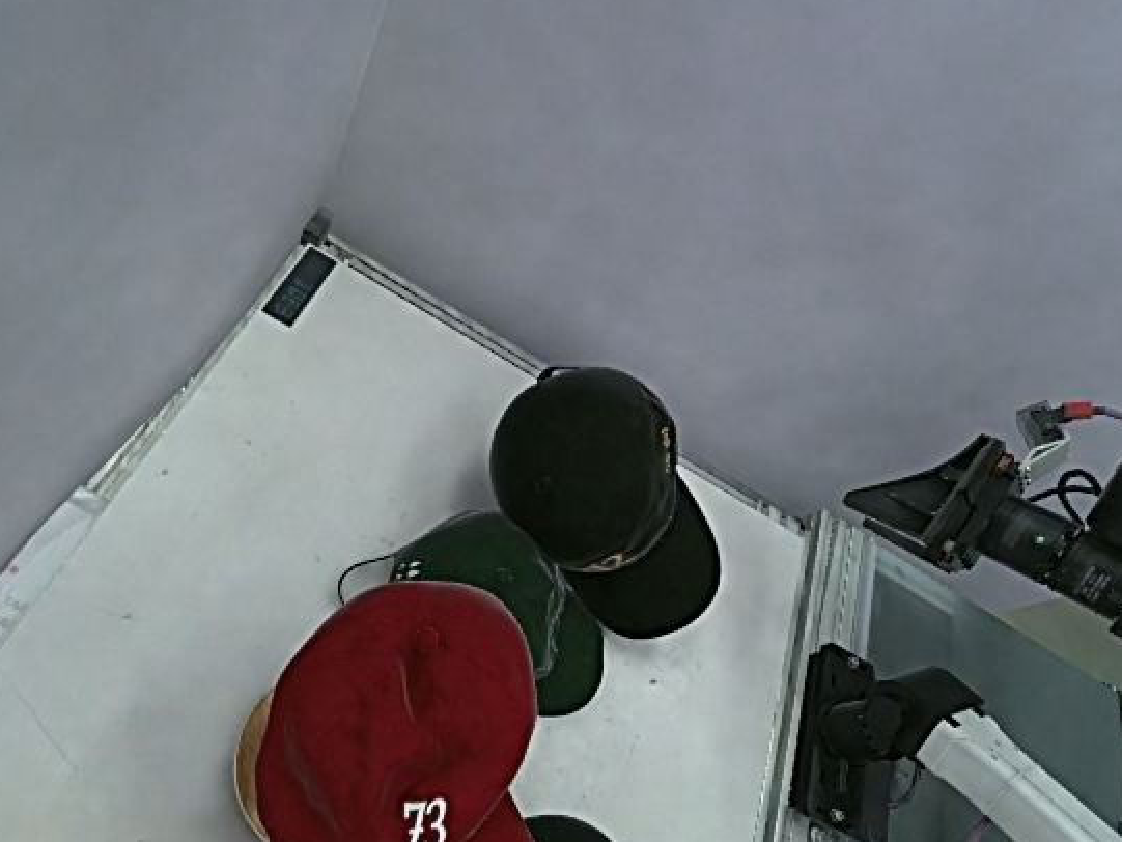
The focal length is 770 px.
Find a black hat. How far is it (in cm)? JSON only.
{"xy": [631, 529], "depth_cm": 66.2}
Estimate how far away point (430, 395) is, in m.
0.845
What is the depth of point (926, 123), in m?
0.604
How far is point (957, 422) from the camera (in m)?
0.826
